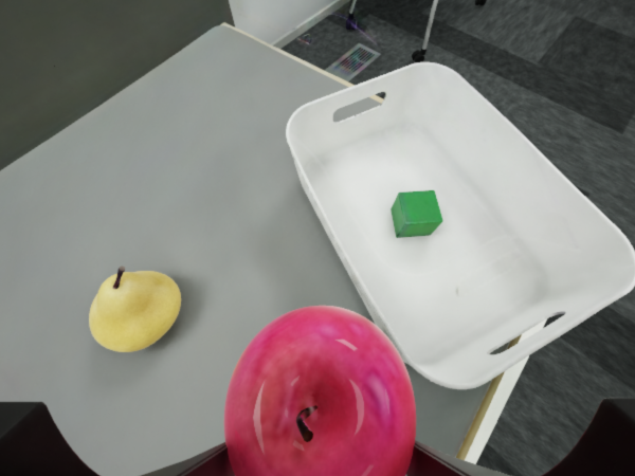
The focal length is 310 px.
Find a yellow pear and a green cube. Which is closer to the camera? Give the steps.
Yellow pear: at (134, 321), depth ≈ 25.6 cm
Green cube: at (415, 221), depth ≈ 31.1 cm
Compare the depths: 25.6 < 31.1
Closer to the camera: yellow pear
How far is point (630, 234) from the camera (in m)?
1.189
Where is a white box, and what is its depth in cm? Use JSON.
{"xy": [491, 233], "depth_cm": 34.9}
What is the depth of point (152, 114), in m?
0.443
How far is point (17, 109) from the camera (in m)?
0.512
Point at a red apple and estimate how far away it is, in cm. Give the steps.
Location: (328, 369)
Edges: (231, 377), (415, 435)
Size in pixels = √((415 - 231)² + (435 - 377)²) = 193 px
Actual size ≈ 7.3 cm
Depth = focal length × actual size / size in pixels = 310 × 7.3 / 193 = 11.7 cm
